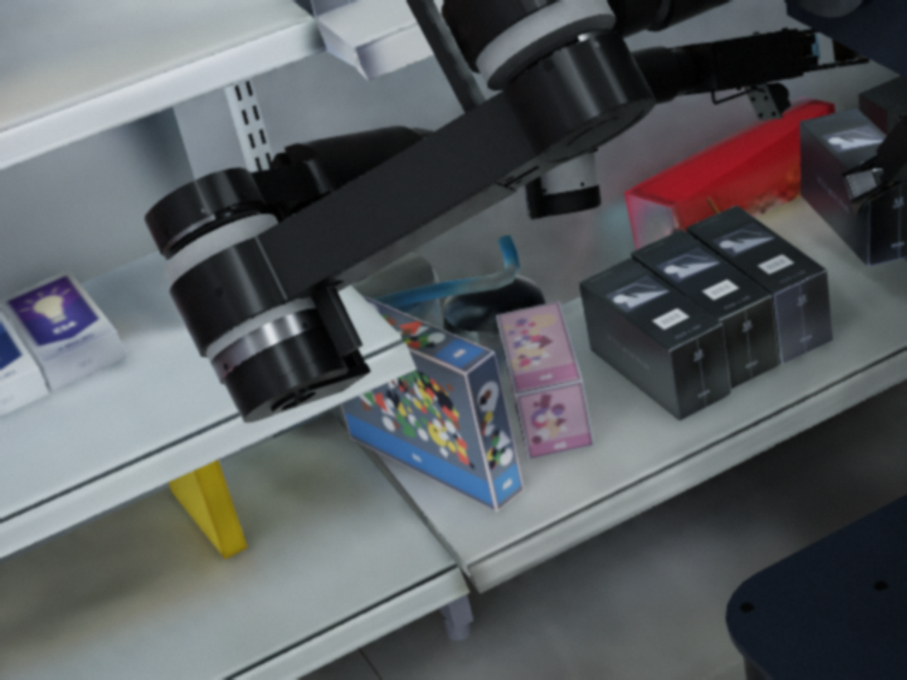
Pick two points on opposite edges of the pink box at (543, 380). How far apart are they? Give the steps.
Real size: about 7.8 cm
Opposite edges: (511, 387), (581, 372)
Size in pixels = sqrt((581 - 511)^2 + (387 - 372)^2) = 72 px
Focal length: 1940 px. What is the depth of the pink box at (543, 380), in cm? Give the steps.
Distance from the camera = focal length * real size / size in pixels = 1940 * 7.8 / 72 = 210.2 cm
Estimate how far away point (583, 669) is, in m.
2.131
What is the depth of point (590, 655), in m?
2.146
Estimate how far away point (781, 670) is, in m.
1.716
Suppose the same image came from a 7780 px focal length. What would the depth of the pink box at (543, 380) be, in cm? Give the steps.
Distance from the camera = focal length * real size / size in pixels = 7780 * 7.8 / 72 = 842.8 cm
